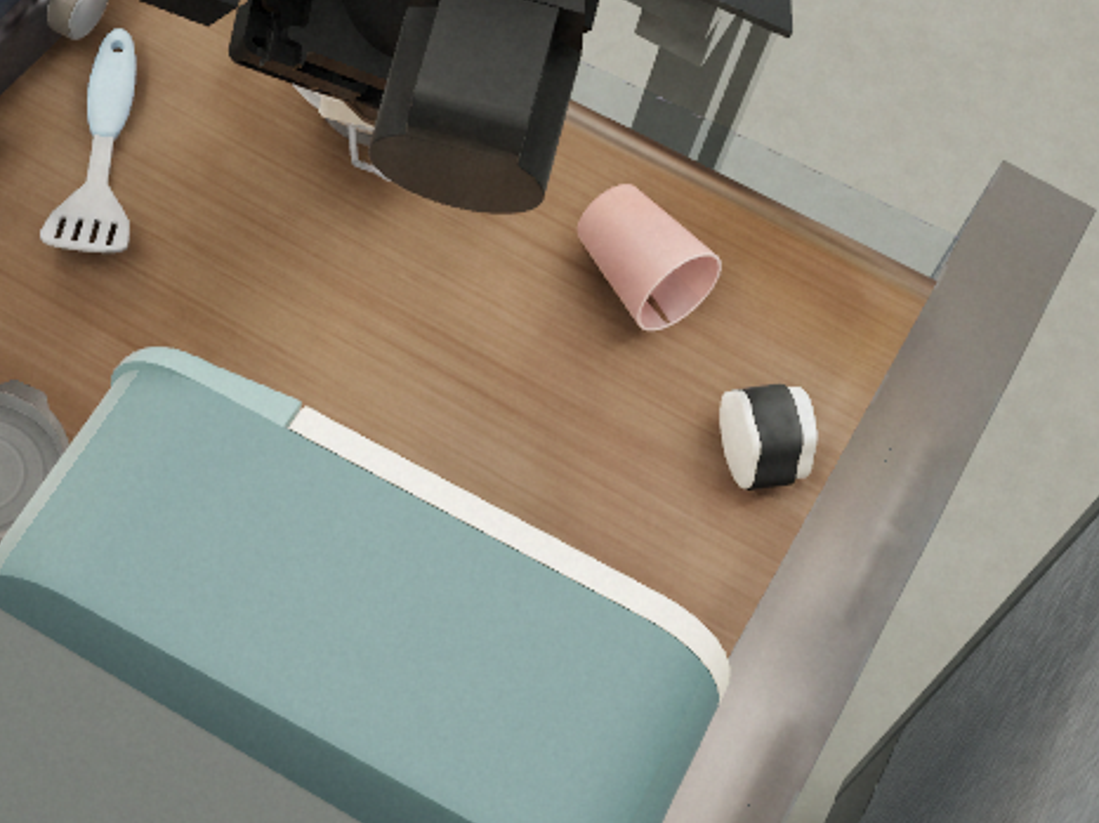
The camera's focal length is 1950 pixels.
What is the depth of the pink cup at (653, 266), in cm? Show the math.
Real size ≈ 6.4 cm
Opposite edges: (589, 203), (695, 308)
Size in the image = sqrt((695 - 589)^2 + (308 - 203)^2) = 149 px
Depth = focal length * real size / size in the image = 1950 * 6.4 / 149 = 83.8 cm
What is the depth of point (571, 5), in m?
0.581
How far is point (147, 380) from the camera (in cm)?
60.9
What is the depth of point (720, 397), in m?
0.815
